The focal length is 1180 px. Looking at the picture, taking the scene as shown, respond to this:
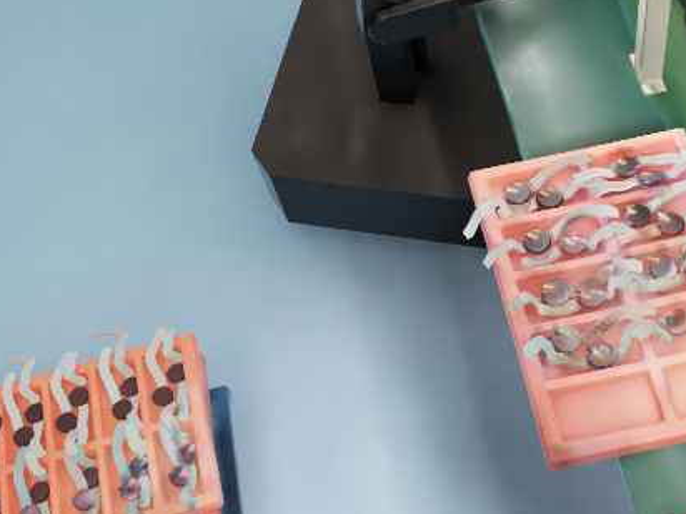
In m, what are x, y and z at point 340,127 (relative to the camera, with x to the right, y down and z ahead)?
(-0.006, -0.294, 2.659)

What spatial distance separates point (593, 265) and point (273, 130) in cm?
102.4

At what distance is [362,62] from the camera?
273.7 cm

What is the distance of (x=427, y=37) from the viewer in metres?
2.742

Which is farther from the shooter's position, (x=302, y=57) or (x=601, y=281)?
(x=302, y=57)

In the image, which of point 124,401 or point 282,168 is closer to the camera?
point 124,401

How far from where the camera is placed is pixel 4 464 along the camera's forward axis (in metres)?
2.439

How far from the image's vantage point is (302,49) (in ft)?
9.139

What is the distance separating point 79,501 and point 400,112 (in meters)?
1.063

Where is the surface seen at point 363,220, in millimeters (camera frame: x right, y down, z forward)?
(48, -84, 2708)

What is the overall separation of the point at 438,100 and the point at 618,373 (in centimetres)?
103.5

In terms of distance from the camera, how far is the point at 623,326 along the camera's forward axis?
184.4cm

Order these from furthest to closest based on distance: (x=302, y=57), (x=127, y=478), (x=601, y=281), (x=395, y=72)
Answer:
(x=302, y=57), (x=395, y=72), (x=127, y=478), (x=601, y=281)

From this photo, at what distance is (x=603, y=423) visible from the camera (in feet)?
5.828

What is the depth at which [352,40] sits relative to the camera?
9.099ft

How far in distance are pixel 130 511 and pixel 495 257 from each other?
920 millimetres

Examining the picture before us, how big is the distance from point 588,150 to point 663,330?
35.1cm

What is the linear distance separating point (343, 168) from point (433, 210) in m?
0.219

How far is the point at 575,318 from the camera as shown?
6.042ft

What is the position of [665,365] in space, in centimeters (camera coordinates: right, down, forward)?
(49.2, 16.6, 178.1)

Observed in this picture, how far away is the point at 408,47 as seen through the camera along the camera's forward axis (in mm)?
2524

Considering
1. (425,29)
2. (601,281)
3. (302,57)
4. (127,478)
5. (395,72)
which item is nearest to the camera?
(601,281)

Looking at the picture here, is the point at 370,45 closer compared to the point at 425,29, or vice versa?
the point at 425,29
